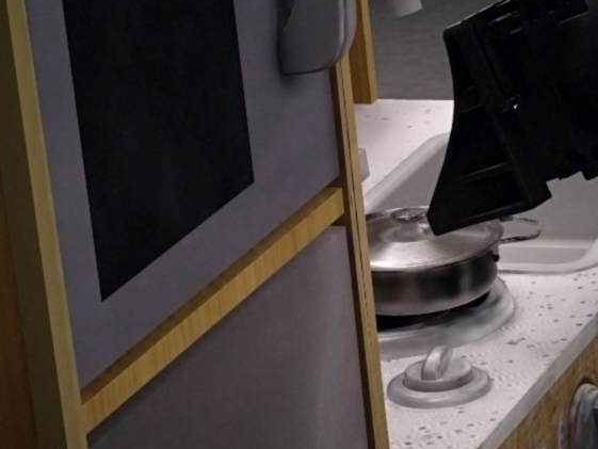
For this image, determine the depth of the silver metal pot seen at (414,284). In feet, please. Tell me briefly.
Answer: Around 5.7 feet.
Range to point (523,347)? In feet, please. Tell me briefly.
Answer: Estimated at 5.8 feet.
Tell me whether the stove knob seen at (439,378) is closer to the camera than point (75,162). (yes/no)
Answer: no
Let me know the depth of point (172,147). In feet, please. Tell me briefly.
Answer: I'd say 4.3 feet.
Is point (422,116) further back in the scene than point (313,269)? (yes/no)
Answer: yes
How far away from the viewer does point (197,234) sit? In feet, please. Tell me briefly.
Answer: Roughly 4.4 feet.
